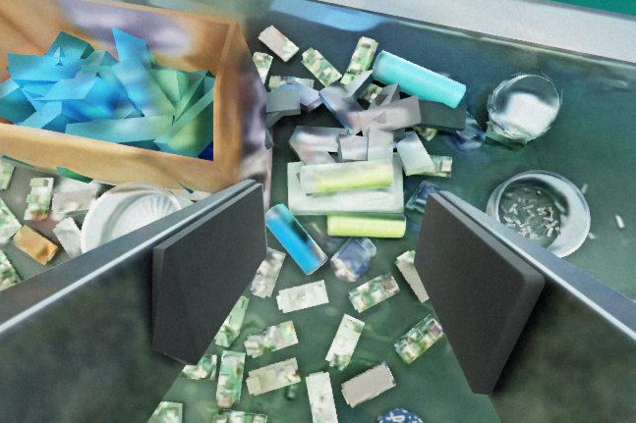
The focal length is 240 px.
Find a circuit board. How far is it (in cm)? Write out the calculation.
Location: (40, 185)
Endpoints: (34, 220), (42, 177)
Apparent size = sqrt((42 - 34)**2 + (220 - 177)**2) = 44 px
Actual size ~ 3.2 cm
Distance = focal length * actual size / apparent size = 240 * 3.2 / 44 = 17.5 cm
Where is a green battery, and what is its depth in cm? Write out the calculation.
Location: (391, 219)
Endpoints: (327, 223), (405, 225)
Apparent size = sqrt((405 - 327)**2 + (225 - 223)**2) = 78 px
Actual size ~ 5.0 cm
Distance = focal length * actual size / apparent size = 240 * 5.0 / 78 = 15.4 cm
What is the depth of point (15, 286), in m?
0.03
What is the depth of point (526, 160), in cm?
17.3
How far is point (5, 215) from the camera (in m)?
0.18
